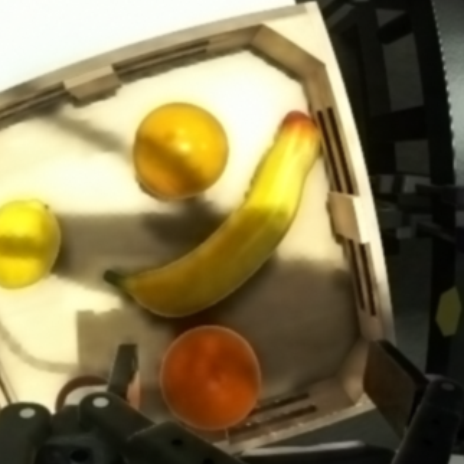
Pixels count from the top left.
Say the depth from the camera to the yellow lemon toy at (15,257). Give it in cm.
26.7 centimetres
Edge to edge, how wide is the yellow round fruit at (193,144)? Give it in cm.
5.7 centimetres
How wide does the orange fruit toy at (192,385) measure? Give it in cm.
6.7 centimetres
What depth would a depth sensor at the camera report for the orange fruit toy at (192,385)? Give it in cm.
27.4 centimetres
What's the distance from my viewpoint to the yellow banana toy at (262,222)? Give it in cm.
27.9 centimetres
